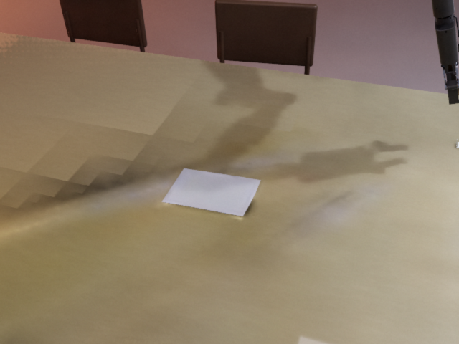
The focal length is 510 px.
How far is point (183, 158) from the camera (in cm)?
141.5
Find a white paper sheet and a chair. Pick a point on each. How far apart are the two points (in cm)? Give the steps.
White paper sheet: at (200, 194), depth ≈ 129.4 cm
Chair: at (276, 30), depth ≈ 211.5 cm
Gap in the image plane ≈ 69.6 cm
Depth gap = 211.5 − 129.4 = 82.1 cm
Distance = √(gap in the image plane² + depth gap²) = √(69.6² + 82.1²) = 107.6 cm
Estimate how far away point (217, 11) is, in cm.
211.8
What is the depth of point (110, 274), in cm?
110.6
